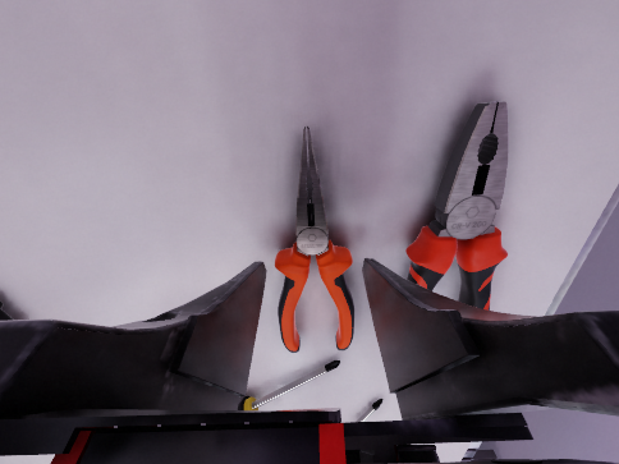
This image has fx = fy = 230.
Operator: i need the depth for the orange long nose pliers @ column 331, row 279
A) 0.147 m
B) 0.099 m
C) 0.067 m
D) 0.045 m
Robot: A
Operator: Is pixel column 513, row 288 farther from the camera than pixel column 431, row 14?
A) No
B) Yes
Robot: B
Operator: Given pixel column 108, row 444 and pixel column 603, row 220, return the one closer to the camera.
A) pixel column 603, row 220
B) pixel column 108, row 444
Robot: B
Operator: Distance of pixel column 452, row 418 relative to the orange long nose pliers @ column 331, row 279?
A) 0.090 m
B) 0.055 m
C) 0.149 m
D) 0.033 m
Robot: A
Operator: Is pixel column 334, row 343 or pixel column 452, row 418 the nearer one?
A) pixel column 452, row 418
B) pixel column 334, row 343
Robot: A
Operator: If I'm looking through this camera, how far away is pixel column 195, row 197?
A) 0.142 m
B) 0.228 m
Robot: A
